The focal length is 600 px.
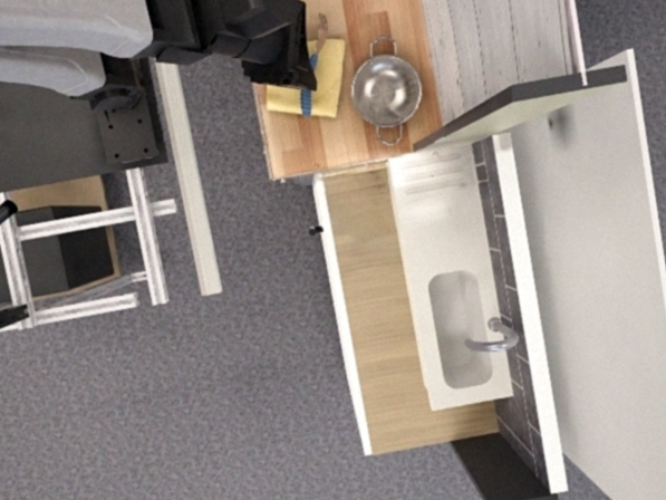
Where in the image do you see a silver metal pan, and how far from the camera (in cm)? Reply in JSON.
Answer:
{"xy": [389, 93], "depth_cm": 83.9}

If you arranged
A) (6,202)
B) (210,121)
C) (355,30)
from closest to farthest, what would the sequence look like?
(6,202), (355,30), (210,121)

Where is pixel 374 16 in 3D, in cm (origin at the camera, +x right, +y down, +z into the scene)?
(5.7, -32.7, 83.2)

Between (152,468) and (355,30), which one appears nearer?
(355,30)

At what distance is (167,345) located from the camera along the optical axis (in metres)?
1.46

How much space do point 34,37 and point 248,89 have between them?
0.95 metres

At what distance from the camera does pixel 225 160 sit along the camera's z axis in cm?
142.9

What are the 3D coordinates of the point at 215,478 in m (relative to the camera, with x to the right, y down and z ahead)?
(-0.291, 0.564, 1.485)

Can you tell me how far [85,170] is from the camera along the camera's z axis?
828 millimetres

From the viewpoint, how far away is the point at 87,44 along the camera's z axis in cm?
53.6

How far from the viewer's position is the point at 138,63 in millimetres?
796

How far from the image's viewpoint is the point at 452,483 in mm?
1511

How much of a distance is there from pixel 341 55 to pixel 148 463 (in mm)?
1129

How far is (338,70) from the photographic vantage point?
0.83m

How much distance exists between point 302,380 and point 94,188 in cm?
66.8

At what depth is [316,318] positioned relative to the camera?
146.6cm

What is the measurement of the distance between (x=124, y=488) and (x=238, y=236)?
685 millimetres

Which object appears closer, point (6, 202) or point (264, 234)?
point (6, 202)
